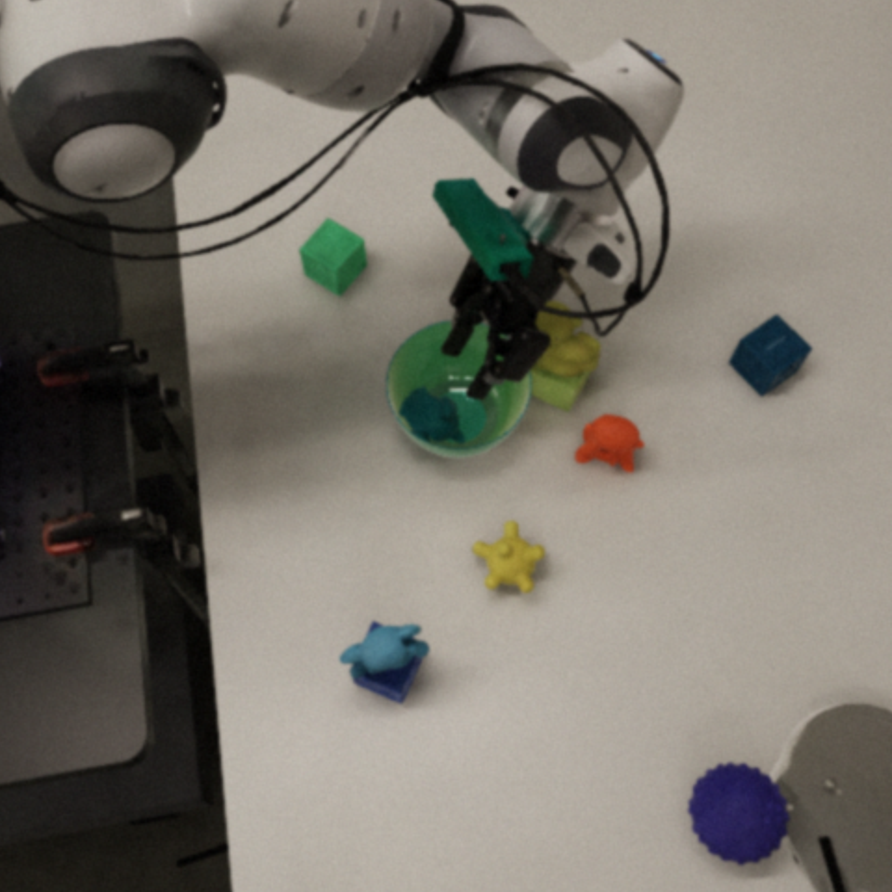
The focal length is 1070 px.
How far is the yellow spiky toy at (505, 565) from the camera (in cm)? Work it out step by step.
Physical size: about 6.2 cm
Endpoints: (485, 579), (536, 544)
Apparent size = sqrt((536 - 485)^2 + (579 - 544)^2) = 62 px
Depth = focal length * physical size / apparent size = 1070 * 6.2 / 62 = 107.0 cm
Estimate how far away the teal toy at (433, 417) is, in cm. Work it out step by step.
Physical size: about 6.6 cm
Endpoints: (401, 404), (458, 427)
Apparent size = sqrt((458 - 401)^2 + (427 - 404)^2) = 61 px
Depth = focal length * physical size / apparent size = 1070 * 6.6 / 61 = 115.8 cm
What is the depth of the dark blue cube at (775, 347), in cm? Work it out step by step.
Physical size: about 7.2 cm
Endpoints: (745, 379), (793, 330)
Apparent size = sqrt((793 - 745)^2 + (379 - 330)^2) = 69 px
Depth = focal length * physical size / apparent size = 1070 * 7.2 / 69 = 111.7 cm
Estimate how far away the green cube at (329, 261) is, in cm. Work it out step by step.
Physical size: about 7.4 cm
Endpoints: (314, 280), (353, 232)
Apparent size = sqrt((353 - 314)^2 + (280 - 232)^2) = 62 px
Depth = focal length * physical size / apparent size = 1070 * 7.4 / 62 = 127.7 cm
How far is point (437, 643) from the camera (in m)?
1.08
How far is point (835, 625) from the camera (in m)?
1.07
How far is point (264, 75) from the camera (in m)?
0.66
